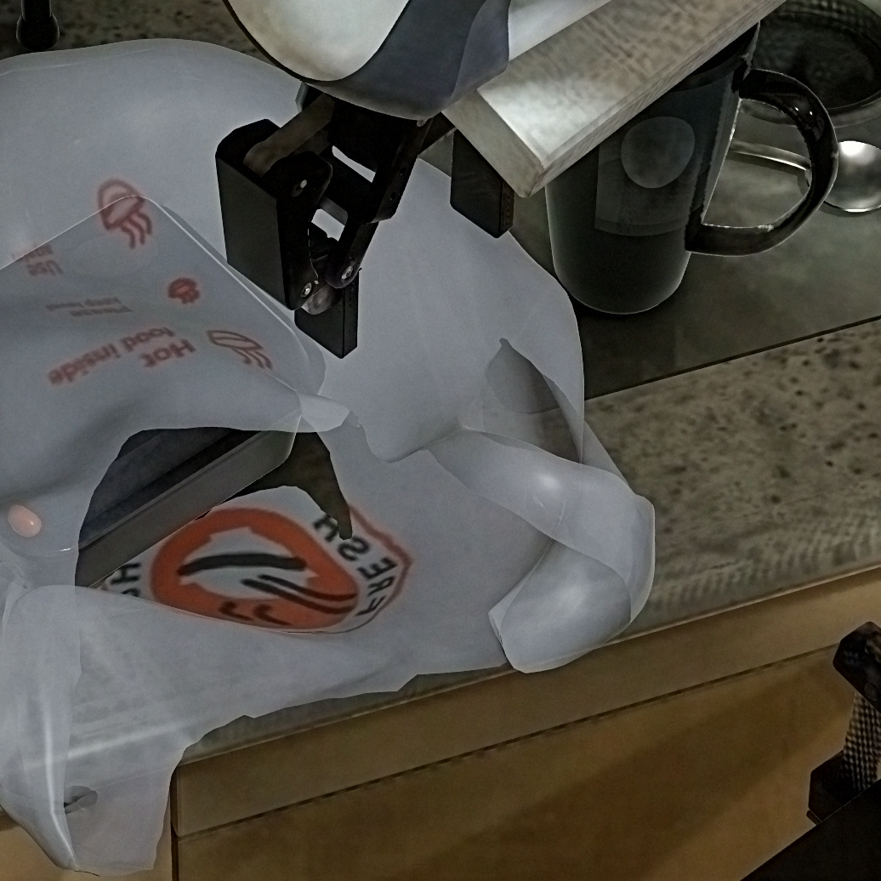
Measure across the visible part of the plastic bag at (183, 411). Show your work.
Real size ≈ 26.1 cm
Edges: (8, 57), (325, 698)
Size in pixels = √((325 − 8)² + (698 − 57)²) = 715 px
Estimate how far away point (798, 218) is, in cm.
162.7
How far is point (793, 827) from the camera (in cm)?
163.3
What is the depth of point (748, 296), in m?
1.72
